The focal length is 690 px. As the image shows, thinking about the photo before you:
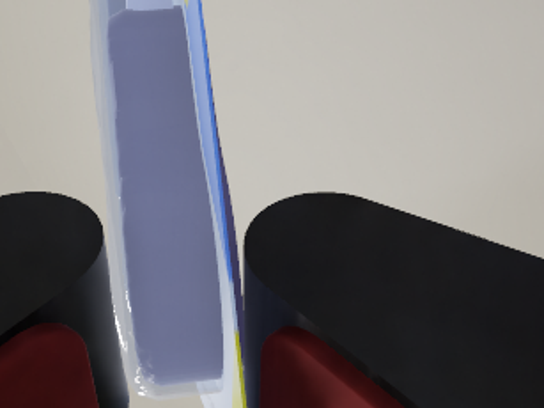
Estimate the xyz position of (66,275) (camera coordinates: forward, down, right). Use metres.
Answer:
(0.091, 0.010, -0.028)

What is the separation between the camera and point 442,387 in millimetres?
79

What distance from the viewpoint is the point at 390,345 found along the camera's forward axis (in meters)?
0.084

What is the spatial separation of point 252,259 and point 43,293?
1.11 inches

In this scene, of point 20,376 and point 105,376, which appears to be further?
point 105,376

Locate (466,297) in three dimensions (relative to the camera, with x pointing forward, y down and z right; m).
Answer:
(0.091, 0.012, 0.025)

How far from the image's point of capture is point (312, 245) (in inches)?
3.85

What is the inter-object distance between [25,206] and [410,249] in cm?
5.7

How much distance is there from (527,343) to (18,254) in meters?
0.067

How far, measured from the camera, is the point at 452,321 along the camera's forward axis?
0.286 feet

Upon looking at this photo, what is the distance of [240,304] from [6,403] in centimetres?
3.5

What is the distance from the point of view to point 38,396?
89mm

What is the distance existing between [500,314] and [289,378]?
0.092 ft

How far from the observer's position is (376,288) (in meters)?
0.091

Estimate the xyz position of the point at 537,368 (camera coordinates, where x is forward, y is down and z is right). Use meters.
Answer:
(0.082, 0.019, 0.031)

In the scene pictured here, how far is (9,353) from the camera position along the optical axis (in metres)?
0.083

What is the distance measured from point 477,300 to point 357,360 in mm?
19

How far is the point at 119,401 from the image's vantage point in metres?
0.113

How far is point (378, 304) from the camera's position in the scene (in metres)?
0.089
